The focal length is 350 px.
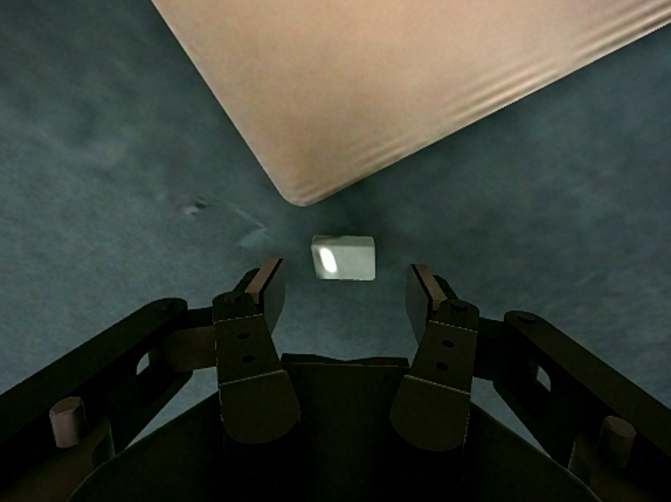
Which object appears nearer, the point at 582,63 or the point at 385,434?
the point at 385,434

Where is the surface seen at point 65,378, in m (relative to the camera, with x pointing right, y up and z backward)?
(-0.056, -0.026, -0.076)

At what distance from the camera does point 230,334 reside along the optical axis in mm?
83

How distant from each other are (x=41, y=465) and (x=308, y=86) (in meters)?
0.115

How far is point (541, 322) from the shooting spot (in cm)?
10.2

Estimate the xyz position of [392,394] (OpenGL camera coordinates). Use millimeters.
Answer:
(12, -29, -74)

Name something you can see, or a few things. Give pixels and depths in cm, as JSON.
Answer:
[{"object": "small block", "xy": [334, 266], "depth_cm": 16.4}]

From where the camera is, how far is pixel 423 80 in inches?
4.46

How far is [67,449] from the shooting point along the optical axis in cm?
6.9

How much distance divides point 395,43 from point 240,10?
50mm

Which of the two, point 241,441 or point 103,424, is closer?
point 241,441

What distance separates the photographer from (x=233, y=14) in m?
0.105

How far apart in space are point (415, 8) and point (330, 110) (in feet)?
0.134

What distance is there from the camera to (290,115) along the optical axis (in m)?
0.122

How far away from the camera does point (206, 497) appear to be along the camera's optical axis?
0.178ft

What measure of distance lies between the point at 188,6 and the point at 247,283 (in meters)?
0.094

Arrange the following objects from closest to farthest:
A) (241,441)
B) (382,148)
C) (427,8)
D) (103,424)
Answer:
(241,441) < (103,424) < (427,8) < (382,148)

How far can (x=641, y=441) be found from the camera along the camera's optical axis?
64mm
